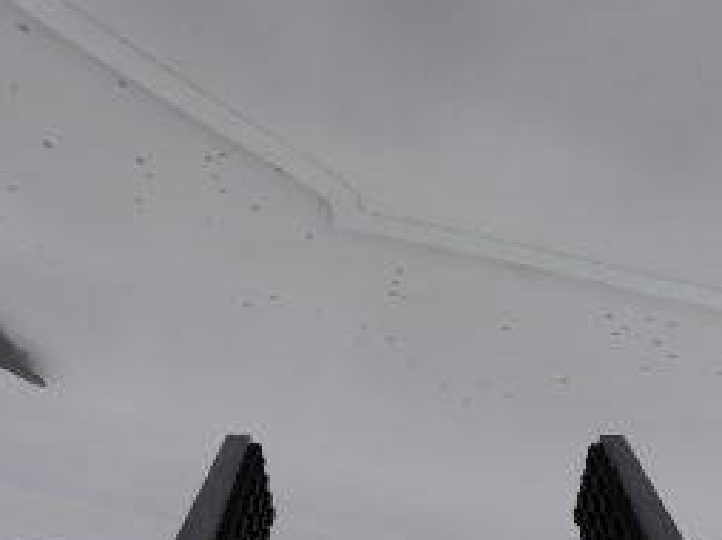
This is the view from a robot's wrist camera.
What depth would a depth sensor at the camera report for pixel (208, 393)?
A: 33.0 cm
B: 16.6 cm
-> A
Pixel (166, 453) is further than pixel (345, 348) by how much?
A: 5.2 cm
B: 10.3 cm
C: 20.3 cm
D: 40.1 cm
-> C
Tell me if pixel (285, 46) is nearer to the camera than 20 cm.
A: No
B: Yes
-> B
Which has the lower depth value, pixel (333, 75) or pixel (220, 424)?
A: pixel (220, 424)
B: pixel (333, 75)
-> B
